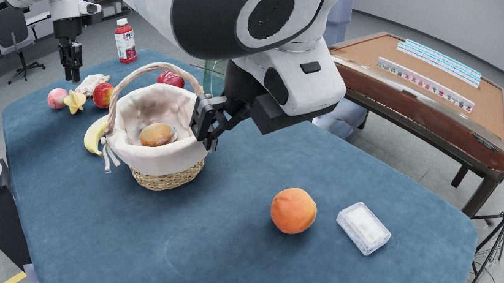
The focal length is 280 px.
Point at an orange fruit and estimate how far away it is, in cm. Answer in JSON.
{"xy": [294, 211], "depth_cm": 41.1}
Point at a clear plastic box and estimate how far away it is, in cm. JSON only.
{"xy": [356, 222], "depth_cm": 44.0}
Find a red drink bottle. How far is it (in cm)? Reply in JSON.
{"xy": [126, 41], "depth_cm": 96.7}
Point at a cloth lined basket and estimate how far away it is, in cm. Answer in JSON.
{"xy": [143, 105], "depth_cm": 57.9}
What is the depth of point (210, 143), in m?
0.37
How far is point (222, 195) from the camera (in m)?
0.52
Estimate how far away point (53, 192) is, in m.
0.52
